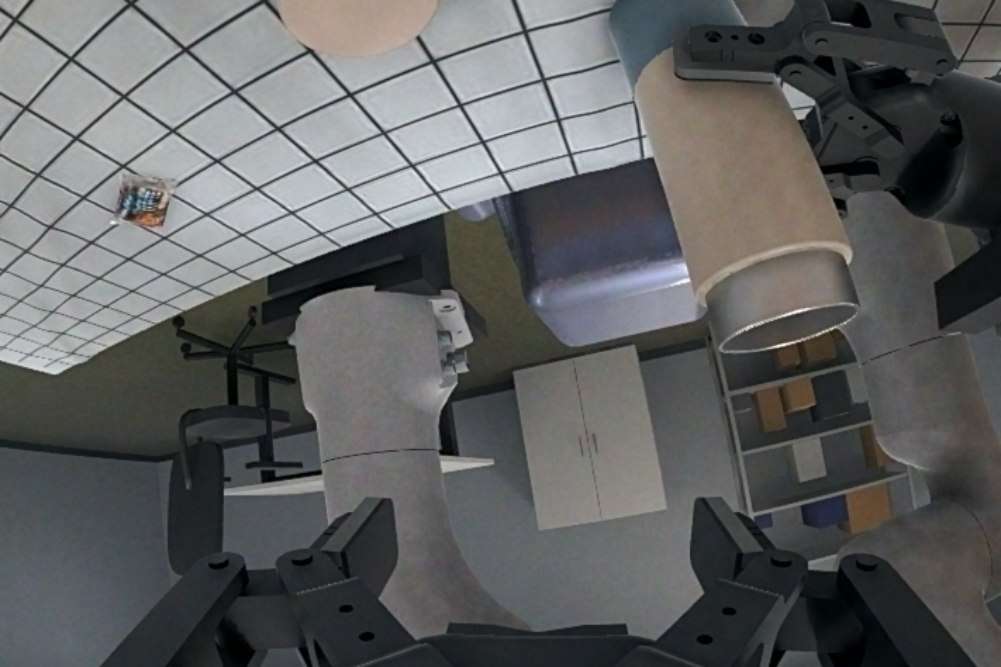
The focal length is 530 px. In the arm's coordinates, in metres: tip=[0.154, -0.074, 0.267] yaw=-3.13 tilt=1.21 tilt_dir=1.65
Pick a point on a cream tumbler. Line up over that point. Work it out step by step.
Cream tumbler: pixel (735, 256)
Spot straight below the gripper: (463, 6)
Error right in the image ≈ 0.075 m
Error up in the image ≈ 0.004 m
Image right, in the arm's axes = (cos(yaw), sin(yaw)) = (cos(-3.13), sin(-3.13)) = (-1.000, -0.012)
Image up, in the arm's axes = (-sin(yaw), cos(yaw)) = (0.012, -1.000)
Move = error right * image right + error up * image up = 0.075 * (-1.000, -0.012) + 0.004 * (0.012, -1.000) = (-0.075, -0.005) m
Goal = tip + move = (0.154, -0.074) + (-0.075, -0.005) = (0.079, -0.079) m
Length of the move = sqrt((-0.075)^2 + (-0.005)^2) = 0.075 m
Lined up already (within 0.02 m)? 0.075 >= 0.02, so no
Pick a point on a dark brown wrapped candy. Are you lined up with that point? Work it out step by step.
Dark brown wrapped candy: pixel (145, 206)
Spot straight below the gripper: (463, 6)
Error right in the image ≈ -0.220 m
Error up in the image ≈ -0.068 m
Image right, in the arm's axes = (cos(yaw), sin(yaw)) = (cos(-3.13), sin(-3.13)) = (-1.000, -0.012)
Image up, in the arm's axes = (-sin(yaw), cos(yaw)) = (0.012, -1.000)
Move = error right * image right + error up * image up = -0.220 * (-1.000, -0.012) + (-0.068) * (0.012, -1.000) = (0.219, 0.071) m
Goal = tip + move = (0.154, -0.074) + (0.219, 0.071) = (0.373, -0.003) m
Length of the move = sqrt(0.219^2 + 0.071^2) = 0.230 m
Lined up (within 0.02 m)? 0.230 >= 0.02, so no
